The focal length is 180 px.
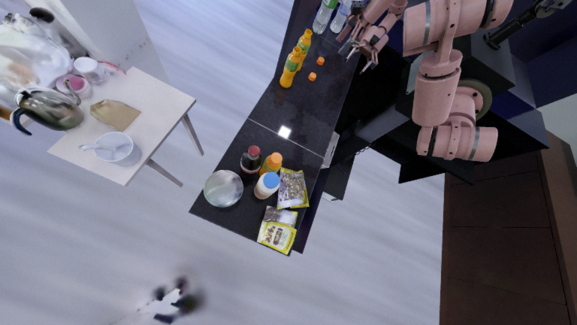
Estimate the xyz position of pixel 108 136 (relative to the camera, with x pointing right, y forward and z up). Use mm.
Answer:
(-804, 808, 116)

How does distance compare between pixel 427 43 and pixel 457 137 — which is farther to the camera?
pixel 457 137

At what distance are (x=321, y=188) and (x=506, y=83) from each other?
813 millimetres

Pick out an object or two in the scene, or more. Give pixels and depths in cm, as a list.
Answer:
- green capped clear water bottle (322, 20): 83.4 cm
- beige bag (104, 110): 83.2 cm
- yellow snack packet (284, 235): 53.2 cm
- steel kettle (64, 112): 78.7 cm

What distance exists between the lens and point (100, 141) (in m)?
0.791

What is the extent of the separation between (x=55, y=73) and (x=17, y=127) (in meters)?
0.295

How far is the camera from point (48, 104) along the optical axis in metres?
0.738

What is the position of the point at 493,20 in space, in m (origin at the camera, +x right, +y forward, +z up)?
(0.313, 0.277, 0.217)

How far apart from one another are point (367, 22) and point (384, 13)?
91.0cm

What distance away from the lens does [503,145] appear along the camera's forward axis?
4.647ft

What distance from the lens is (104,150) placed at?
32.35 inches

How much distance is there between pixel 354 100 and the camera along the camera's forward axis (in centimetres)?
139.3

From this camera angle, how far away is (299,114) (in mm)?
718

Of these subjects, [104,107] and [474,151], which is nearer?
[474,151]

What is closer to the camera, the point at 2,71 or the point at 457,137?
the point at 457,137

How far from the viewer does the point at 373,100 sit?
1.451m

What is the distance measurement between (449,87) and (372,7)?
30.3 cm

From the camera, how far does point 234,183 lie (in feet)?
1.509
